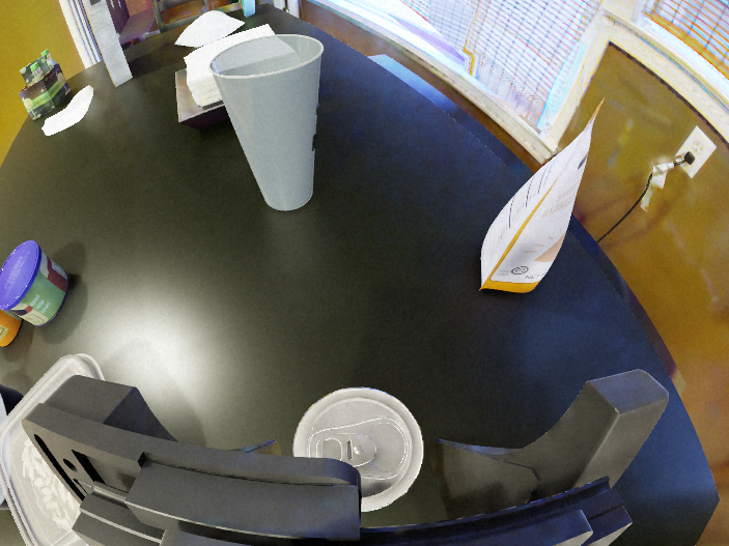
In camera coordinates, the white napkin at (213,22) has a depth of 0.685 m.
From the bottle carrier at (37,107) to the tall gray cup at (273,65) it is 0.905 m.
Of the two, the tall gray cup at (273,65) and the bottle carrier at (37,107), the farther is the bottle carrier.
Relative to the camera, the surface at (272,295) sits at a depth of 0.297 m.
